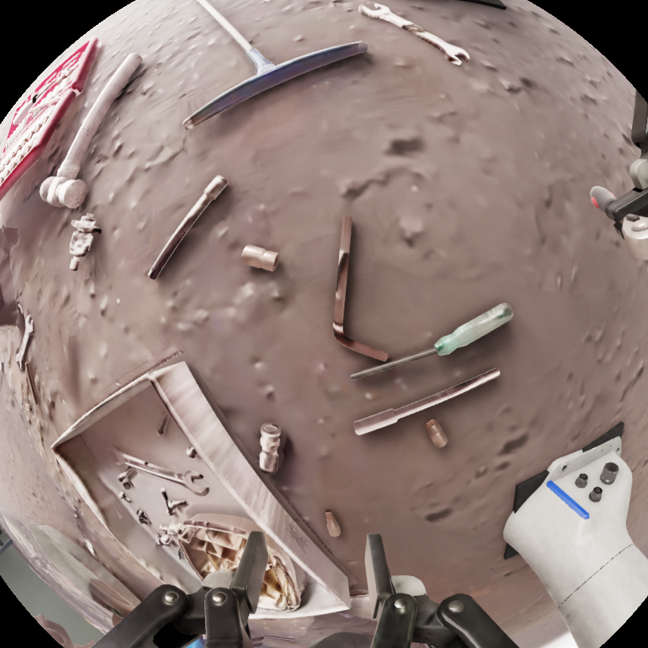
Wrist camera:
the green screwdriver seen at <506, 313> to the grey hammer seen at <65, 190> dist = 430 millimeters
the larger silver socket seen at <272, 462> z distance from camera = 213 millimeters
the green screwdriver seen at <506, 313> z distance from camera = 184 millimeters
distance camera to the grey hammer seen at <65, 190> = 173 millimeters
